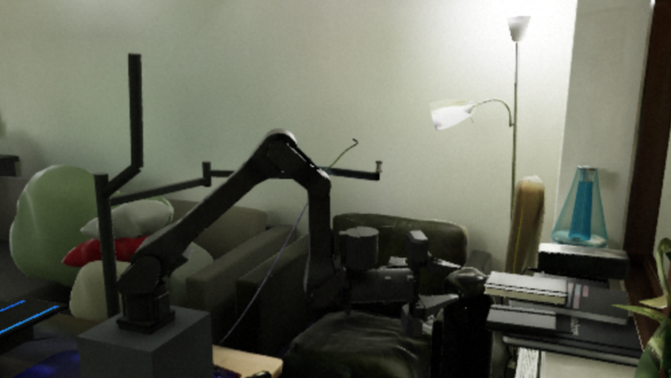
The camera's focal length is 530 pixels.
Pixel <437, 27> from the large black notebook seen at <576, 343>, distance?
Approximately 1.79 m.
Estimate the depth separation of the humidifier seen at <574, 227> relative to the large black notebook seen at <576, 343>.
Approximately 0.31 m.
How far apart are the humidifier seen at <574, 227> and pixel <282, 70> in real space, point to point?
Approximately 1.84 m.
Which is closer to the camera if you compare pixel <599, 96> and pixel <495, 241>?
Pixel <599, 96>.
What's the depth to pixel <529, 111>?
Approximately 2.19 m.
